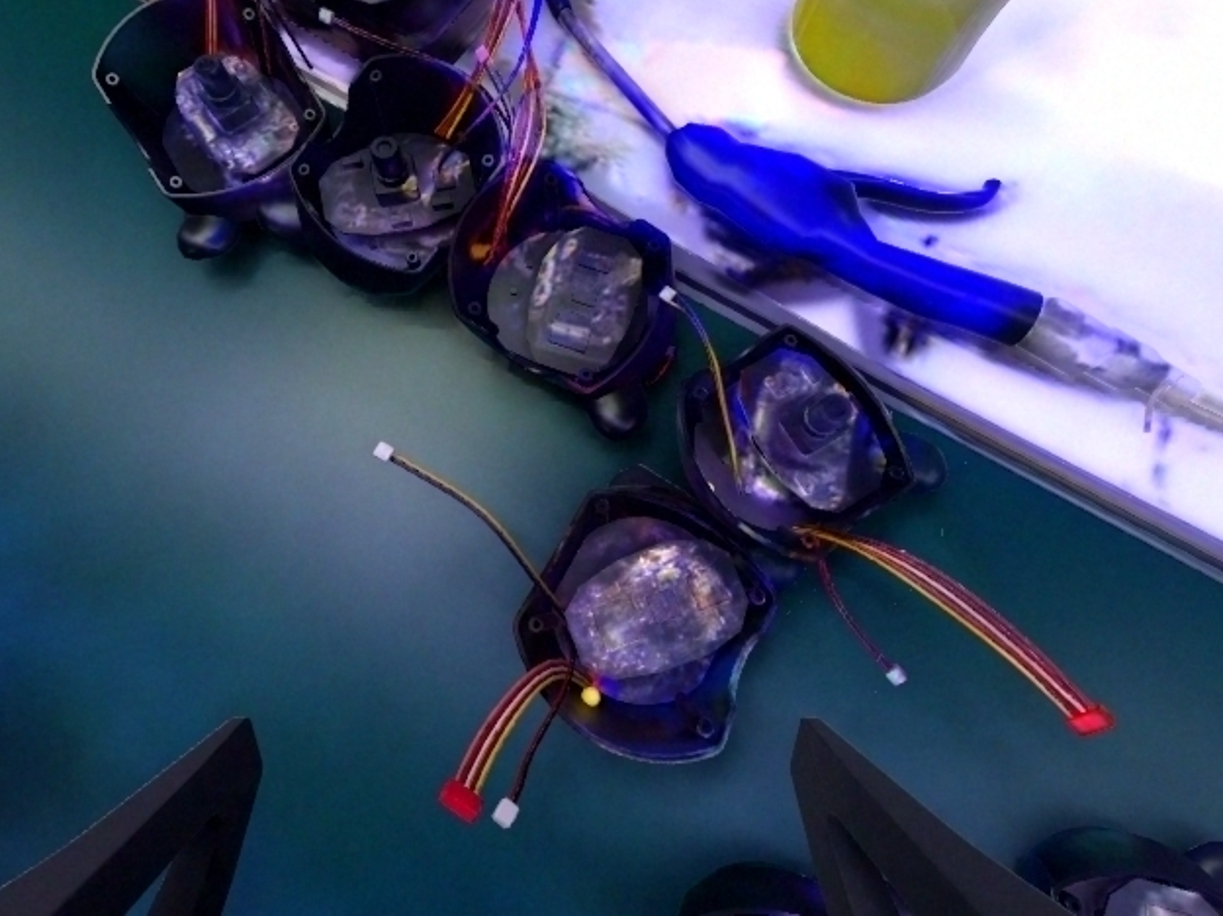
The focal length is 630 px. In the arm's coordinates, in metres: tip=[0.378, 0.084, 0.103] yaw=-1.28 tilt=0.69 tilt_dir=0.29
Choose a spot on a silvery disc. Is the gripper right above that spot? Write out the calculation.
Silvery disc: pixel (656, 592)
Spot straight below the gripper: (532, 685)
Error right in the image ≈ 0.044 m
Error up in the image ≈ 0.029 m
Image right, in the arm's axes = (cos(yaw), sin(yaw)) = (cos(-1.28), sin(-1.28)) = (0.287, -0.958)
Image up, in the arm's axes = (-sin(yaw), cos(yaw)) = (0.958, 0.287)
Move = error right × image right + error up × image up = 0.044 × (0.287, -0.958) + 0.029 × (0.958, 0.287) = (0.040, -0.034) m
Goal = tip + move = (0.378, 0.084) + (0.040, -0.034) = (0.418, 0.050) m
Distance to move = √(0.040² + (-0.034)²) = 0.052 m
Lined up (within 0.02 m)? 0.052 ≥ 0.02, so no
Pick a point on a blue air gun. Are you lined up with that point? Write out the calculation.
Blue air gun: pixel (820, 206)
Spot straight below the gripper: (532, 685)
Error right in the image ≈ 0.119 m
Error up in the image ≈ 0.184 m
Image right, in the arm's axes = (cos(yaw), sin(yaw)) = (cos(-1.28), sin(-1.28)) = (0.287, -0.958)
Image up, in the arm's axes = (-sin(yaw), cos(yaw)) = (0.958, 0.287)
Move = error right × image right + error up × image up = 0.119 × (0.287, -0.958) + 0.184 × (0.958, 0.287) = (0.210, -0.061) m
Goal = tip + move = (0.378, 0.084) + (0.210, -0.061) = (0.588, 0.023) m
Distance to move = √(0.210² + (-0.061)²) = 0.219 m
Lined up (within 0.02 m)? 0.219 ≥ 0.02, so no
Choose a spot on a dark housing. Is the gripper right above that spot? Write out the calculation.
Dark housing: pixel (711, 400)
Spot straight below the gripper: (532, 685)
Error right in the image ≈ 0.072 m
Error up in the image ≈ 0.105 m
Image right, in the arm's axes = (cos(yaw), sin(yaw)) = (cos(-1.28), sin(-1.28)) = (0.287, -0.958)
Image up, in the arm's axes = (-sin(yaw), cos(yaw)) = (0.958, 0.287)
Move = error right × image right + error up × image up = 0.072 × (0.287, -0.958) + 0.105 × (0.958, 0.287) = (0.121, -0.039) m
Goal = tip + move = (0.378, 0.084) + (0.121, -0.039) = (0.499, 0.045) m
Distance to move = √(0.121² + (-0.039)²) = 0.127 m
Lined up (within 0.02 m)? 0.127 ≥ 0.02, so no
